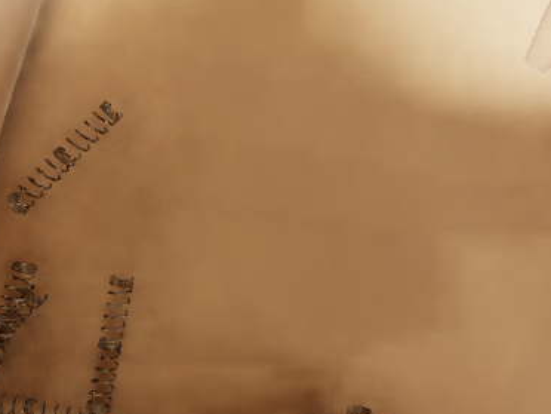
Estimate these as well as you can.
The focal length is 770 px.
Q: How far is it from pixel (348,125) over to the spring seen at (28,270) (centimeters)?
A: 5.8 cm
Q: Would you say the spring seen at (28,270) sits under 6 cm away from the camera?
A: no
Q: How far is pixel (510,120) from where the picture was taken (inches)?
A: 5.1 in
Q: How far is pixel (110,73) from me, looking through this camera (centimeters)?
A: 13.2 cm
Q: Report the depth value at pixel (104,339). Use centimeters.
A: 13.6 cm
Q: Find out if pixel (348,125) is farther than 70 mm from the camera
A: yes
